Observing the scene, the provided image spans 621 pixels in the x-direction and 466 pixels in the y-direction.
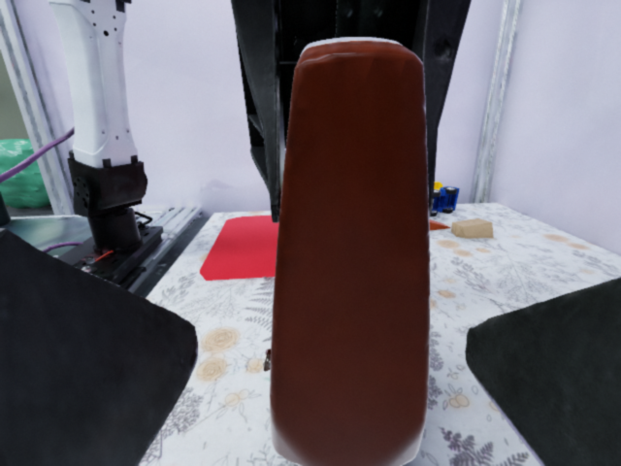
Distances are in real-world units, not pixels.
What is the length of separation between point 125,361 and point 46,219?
87.5 cm

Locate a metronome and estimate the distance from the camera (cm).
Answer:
[366,324], 13.0 cm

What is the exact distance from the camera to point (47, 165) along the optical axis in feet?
2.401

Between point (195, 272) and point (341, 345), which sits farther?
point (195, 272)

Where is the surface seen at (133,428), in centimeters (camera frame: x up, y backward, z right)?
(-4.1, -6.6, -3.7)

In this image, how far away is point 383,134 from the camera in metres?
0.099

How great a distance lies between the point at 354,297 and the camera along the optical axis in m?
0.125

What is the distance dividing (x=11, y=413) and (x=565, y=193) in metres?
0.763

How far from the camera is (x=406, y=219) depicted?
0.364 ft

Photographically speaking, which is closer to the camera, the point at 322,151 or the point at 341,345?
the point at 322,151

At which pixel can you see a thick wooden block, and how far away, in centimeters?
(481, 225), 56.4 centimeters

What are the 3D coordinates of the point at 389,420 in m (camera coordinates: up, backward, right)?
(-0.090, -0.151, 0.038)

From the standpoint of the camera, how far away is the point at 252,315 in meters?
0.364

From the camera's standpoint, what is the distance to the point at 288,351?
0.138 m

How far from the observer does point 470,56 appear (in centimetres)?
72.5

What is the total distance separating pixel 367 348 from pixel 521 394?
6.7 cm

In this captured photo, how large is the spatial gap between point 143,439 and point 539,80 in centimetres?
83.9

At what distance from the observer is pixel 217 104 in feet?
2.378

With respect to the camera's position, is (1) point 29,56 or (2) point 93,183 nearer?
(2) point 93,183
